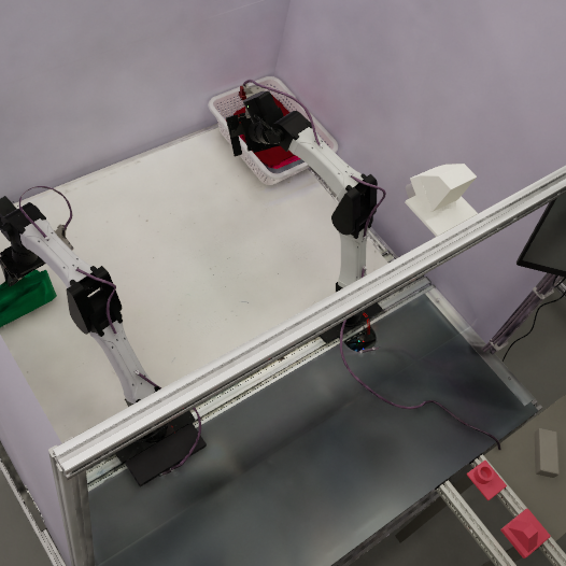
Q1. What's the camera depth reading for the white basket at (266, 173)? Round it. Use a full sentence.
A1. Along the camera's viewing axis, the white basket at (266, 173) is 2.2 metres out.

Q2. What's the camera's distance to the spot at pixel (407, 123)? Round it. Use a full sentence.
A2. From where the picture was taken, the spot at pixel (407, 123) is about 2.0 metres away.

Q3. The spot at pixel (263, 377) — depth? Round it. Use a full sentence.
A3. From the lens, the spot at pixel (263, 377) is about 2.0 metres away.

Q4. Estimate the distance from the camera to the spot at pixel (147, 78). Round it. Use a full sentence.
A4. The distance between the camera and the spot at pixel (147, 78) comes out to 2.1 metres.

Q5. The spot at pixel (20, 110) is less than 1.1 metres from camera, true?
A5. no

